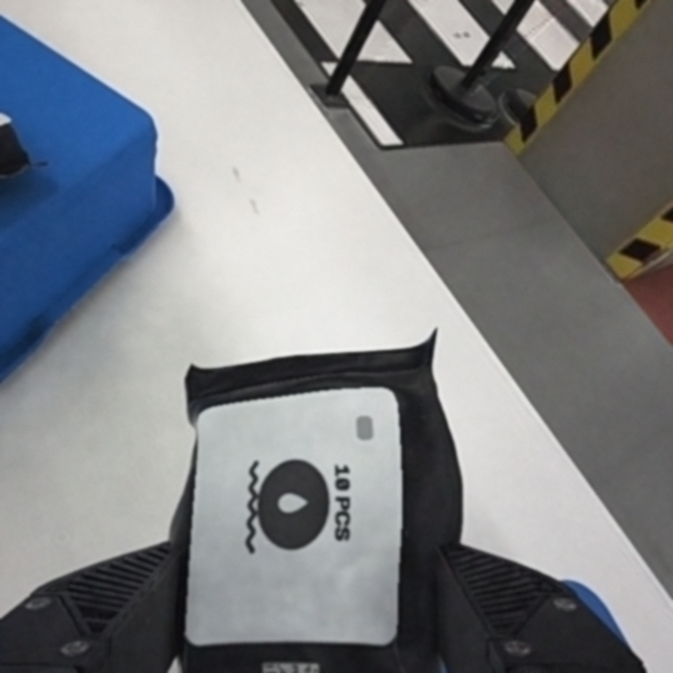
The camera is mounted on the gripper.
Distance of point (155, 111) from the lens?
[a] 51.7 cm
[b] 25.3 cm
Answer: a
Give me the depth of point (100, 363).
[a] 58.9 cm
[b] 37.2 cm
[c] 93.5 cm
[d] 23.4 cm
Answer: b
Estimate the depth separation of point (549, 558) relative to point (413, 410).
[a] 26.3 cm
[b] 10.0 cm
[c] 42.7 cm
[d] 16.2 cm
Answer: a
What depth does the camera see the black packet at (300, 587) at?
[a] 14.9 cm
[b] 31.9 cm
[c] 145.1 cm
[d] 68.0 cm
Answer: a
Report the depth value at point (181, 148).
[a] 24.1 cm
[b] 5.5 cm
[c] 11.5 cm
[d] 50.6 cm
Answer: d
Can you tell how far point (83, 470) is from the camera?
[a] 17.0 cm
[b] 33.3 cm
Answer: b
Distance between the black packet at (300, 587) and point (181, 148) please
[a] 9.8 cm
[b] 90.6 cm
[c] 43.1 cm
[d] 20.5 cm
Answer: c
